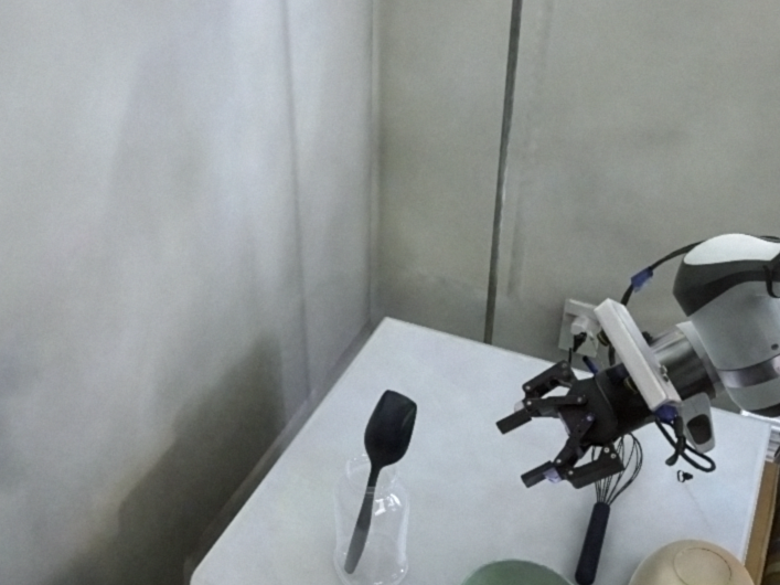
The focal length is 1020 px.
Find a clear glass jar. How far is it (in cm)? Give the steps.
Position in the image: (383, 541)
Edges: (335, 522), (408, 522)
Apparent span = 408 - 335 = 73 px
True span ≈ 8.2 cm
Distance from the camera = focal length × true span / apparent span = 1020 × 8.2 / 73 = 114.6 cm
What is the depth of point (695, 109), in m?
1.641
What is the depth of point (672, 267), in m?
1.819
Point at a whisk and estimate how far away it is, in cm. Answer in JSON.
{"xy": [589, 560], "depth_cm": 120.7}
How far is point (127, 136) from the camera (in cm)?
122.4
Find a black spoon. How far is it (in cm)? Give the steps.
Position in the image: (393, 406)
Edges: (364, 433), (408, 447)
Apparent span = √((408 - 364)² + (447 - 433)²) = 46 px
True span ≈ 5.2 cm
Distance from the camera = focal length × true span / apparent span = 1020 × 5.2 / 46 = 115.3 cm
